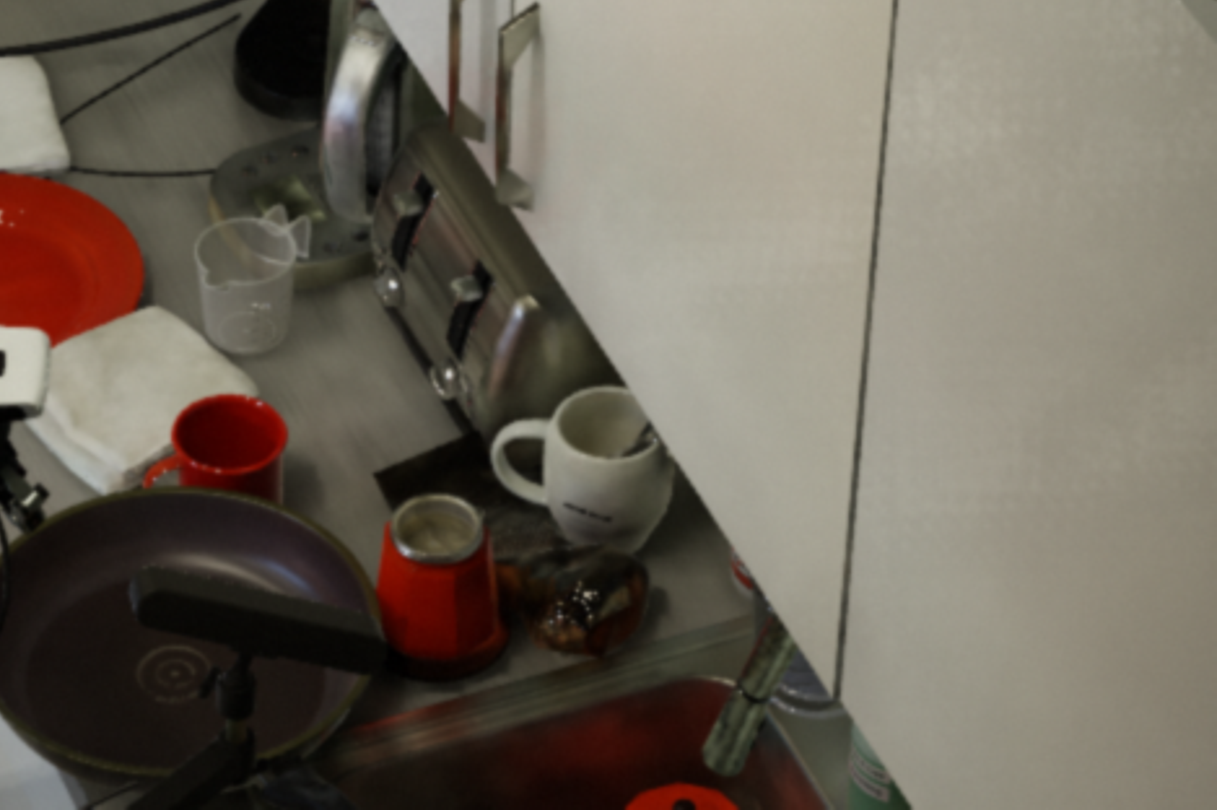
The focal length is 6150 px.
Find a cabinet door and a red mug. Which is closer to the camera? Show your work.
Cabinet door: at (668, 164), depth: about 402.0 cm
Red mug: at (232, 460), depth: about 485.2 cm
Compare the depths: 402.0 < 485.2
Closer to the camera: cabinet door
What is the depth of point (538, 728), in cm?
466.0
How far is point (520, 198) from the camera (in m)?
4.29
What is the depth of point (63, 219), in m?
5.08
